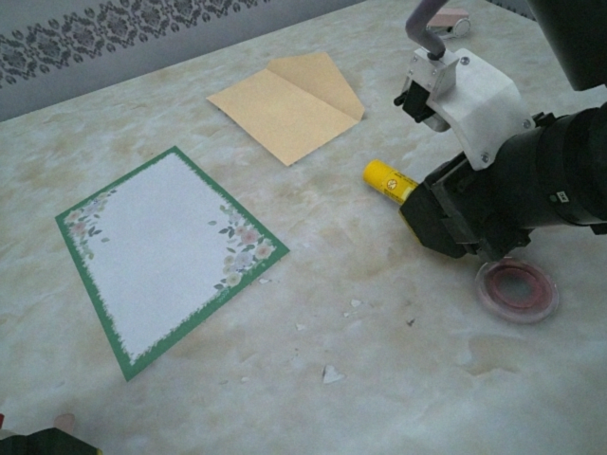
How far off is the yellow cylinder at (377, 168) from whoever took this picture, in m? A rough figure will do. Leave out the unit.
0.32
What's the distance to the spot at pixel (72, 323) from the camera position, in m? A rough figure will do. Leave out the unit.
0.30
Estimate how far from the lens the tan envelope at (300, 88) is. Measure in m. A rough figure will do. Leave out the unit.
0.47
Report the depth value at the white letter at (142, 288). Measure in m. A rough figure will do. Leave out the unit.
0.31
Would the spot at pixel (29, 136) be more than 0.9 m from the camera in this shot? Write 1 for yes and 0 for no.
0
